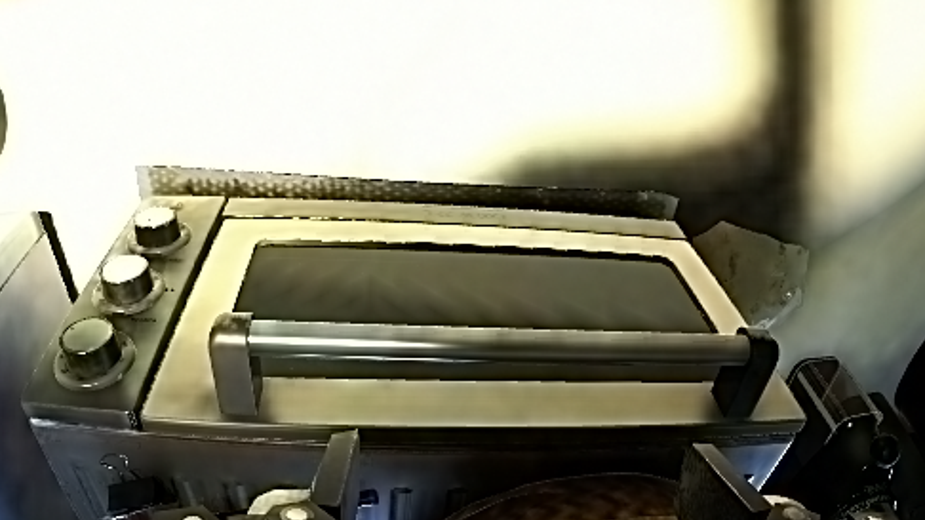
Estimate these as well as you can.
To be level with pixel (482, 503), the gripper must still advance 114 mm.
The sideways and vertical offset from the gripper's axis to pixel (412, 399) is 30 mm left and 31 mm down.
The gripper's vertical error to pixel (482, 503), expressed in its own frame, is 85 mm down.
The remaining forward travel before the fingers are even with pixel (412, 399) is 121 mm.
